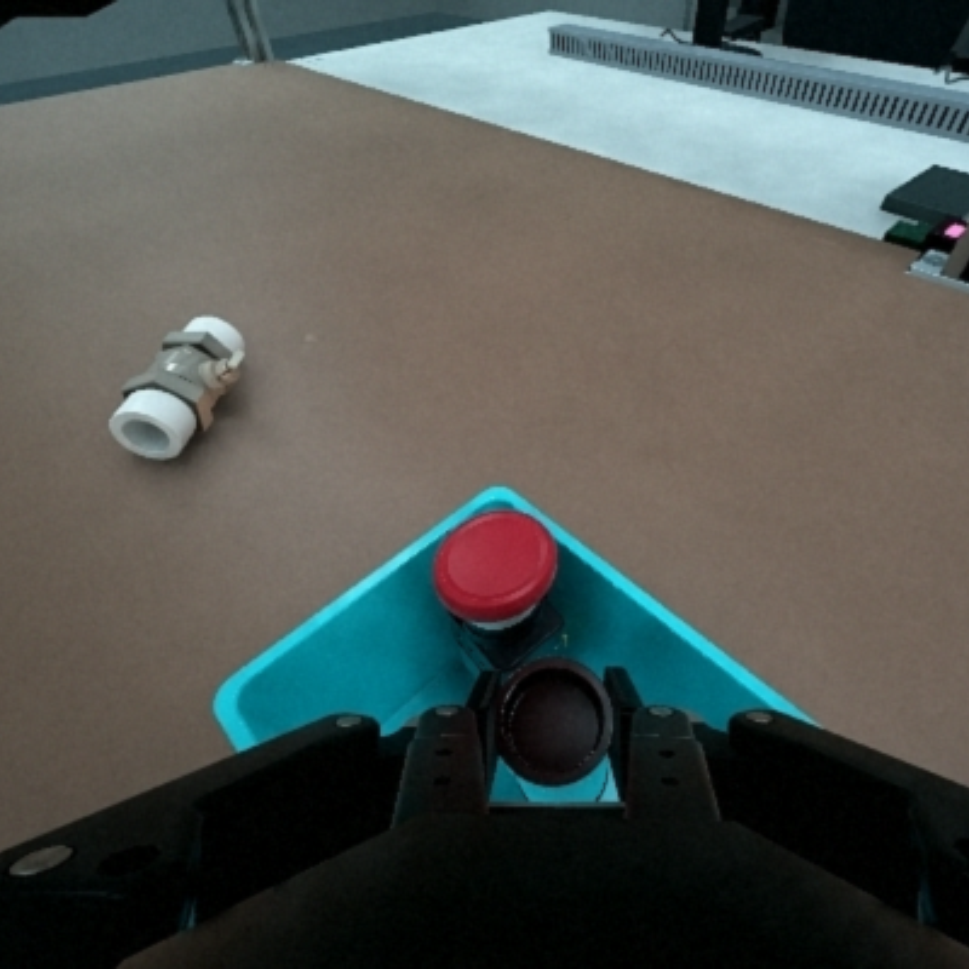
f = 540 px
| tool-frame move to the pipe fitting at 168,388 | 0.210m to the left; 0.126m up; 0.130m forward |
